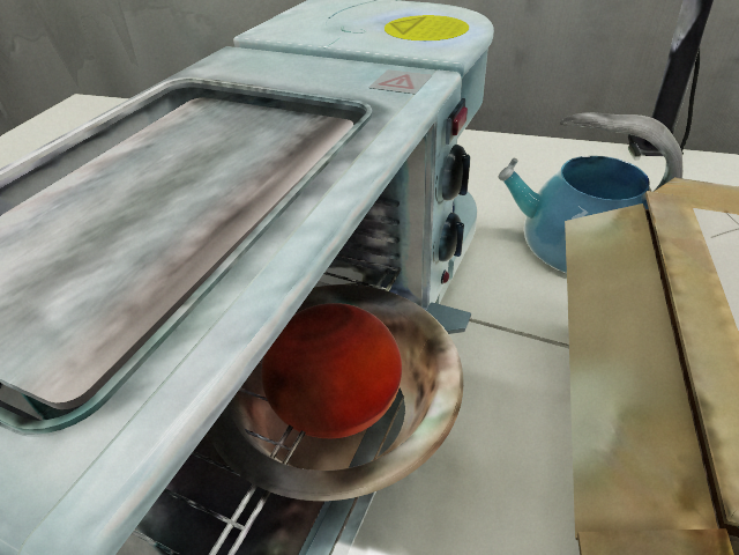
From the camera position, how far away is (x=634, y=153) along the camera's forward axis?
620mm

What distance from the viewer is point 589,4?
76.3 centimetres

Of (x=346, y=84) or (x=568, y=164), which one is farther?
(x=568, y=164)

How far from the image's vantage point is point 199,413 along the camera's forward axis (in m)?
0.144

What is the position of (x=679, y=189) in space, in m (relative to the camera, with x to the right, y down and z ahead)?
(0.216, -0.062, 0.353)

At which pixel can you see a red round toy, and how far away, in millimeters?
(307, 370), 264 millimeters

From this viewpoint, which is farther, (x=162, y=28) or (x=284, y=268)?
(x=162, y=28)

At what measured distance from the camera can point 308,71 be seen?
32.9 cm

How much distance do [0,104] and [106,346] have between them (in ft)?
4.889

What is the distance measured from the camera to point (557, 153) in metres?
0.643

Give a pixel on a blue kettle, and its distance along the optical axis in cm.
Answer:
(620,182), 50.5 cm

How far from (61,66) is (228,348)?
48.97 inches

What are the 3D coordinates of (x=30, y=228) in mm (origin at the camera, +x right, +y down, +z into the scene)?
(-146, -21, 218)

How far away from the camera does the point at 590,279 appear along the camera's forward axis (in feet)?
1.052

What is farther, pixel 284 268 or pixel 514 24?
pixel 514 24

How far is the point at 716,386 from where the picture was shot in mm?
233

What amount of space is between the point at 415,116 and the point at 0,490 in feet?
0.764

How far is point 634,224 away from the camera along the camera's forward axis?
339 millimetres

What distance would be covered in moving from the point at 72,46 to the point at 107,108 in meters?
0.419
